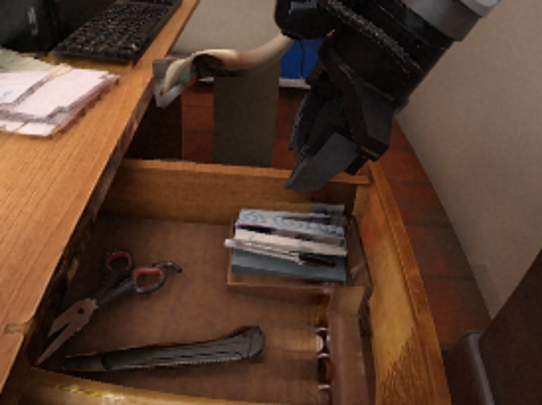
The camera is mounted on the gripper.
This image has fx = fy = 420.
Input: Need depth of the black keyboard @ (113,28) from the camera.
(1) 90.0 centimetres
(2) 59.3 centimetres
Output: 2
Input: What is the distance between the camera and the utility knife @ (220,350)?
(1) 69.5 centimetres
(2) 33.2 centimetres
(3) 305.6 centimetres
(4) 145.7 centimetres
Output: 2
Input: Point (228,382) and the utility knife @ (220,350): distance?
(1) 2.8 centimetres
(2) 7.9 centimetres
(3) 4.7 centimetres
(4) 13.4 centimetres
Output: 1
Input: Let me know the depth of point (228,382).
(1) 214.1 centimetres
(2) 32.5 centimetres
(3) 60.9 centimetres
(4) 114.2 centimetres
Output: 2
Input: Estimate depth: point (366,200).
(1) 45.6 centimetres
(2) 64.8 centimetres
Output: 1
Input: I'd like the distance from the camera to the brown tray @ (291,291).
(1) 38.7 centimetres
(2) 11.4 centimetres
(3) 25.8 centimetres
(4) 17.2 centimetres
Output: 1
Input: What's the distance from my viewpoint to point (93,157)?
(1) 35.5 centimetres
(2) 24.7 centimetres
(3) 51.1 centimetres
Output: 1
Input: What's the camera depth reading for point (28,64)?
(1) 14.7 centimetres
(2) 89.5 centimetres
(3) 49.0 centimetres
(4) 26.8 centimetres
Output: 3
